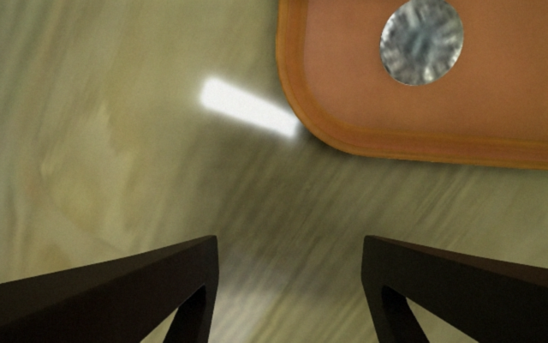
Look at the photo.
**Question:** What's the camera's distance to the silver coin at (x=423, y=40)? Round it.
**Answer:** 3 inches

**Question:** How far apart are the silver coin at (x=423, y=40) and the spot at (x=302, y=252) in real space, point to point? Round it.
**Answer:** 3 inches

**Question:** I need to know if the spot at (x=213, y=190) is closer than 8 inches to the camera. (Y/N)
**Answer:** Y

**Question:** I need the actual distance from the spot at (x=165, y=210) to the spot at (x=528, y=124), not the on-screen one. Round it.
**Answer:** 5 inches

**Question:** How far back from the lens is the spot at (x=528, y=124)? Round it.
**Answer:** 4 inches

**Question:** Out of the spot at (x=215, y=293) and the spot at (x=302, y=252), which one is the farther away?
**Answer:** the spot at (x=302, y=252)

